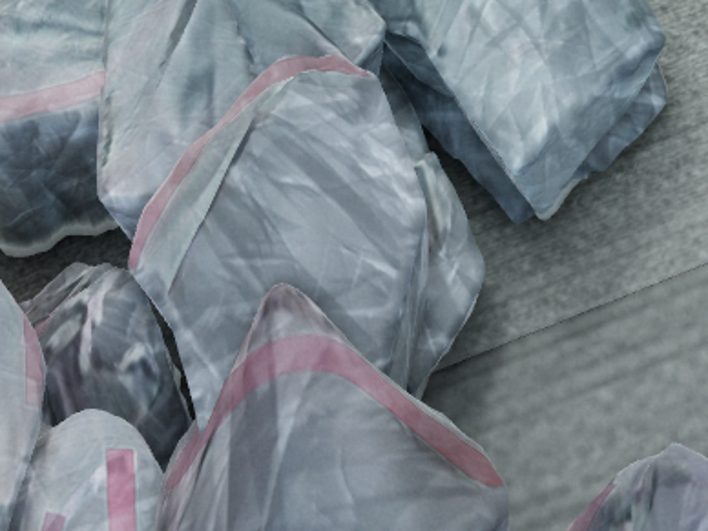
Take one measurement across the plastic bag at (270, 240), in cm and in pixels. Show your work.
Actual size: about 24.3 cm
Opposite edges: (131, 273), (425, 204)
Size in the image = sqrt((425 - 131)^2 + (273 - 204)^2) = 302 px
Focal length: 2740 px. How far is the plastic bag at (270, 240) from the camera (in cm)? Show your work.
Depth = focal length * actual size / size in the image = 2740 * 24.3 / 302 = 220.5 cm
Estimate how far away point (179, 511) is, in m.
2.112
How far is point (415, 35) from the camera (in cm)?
231.3
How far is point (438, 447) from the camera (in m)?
2.096
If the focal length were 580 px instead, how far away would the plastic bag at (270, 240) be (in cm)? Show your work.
Depth = focal length * actual size / size in the image = 580 * 24.3 / 302 = 46.7 cm
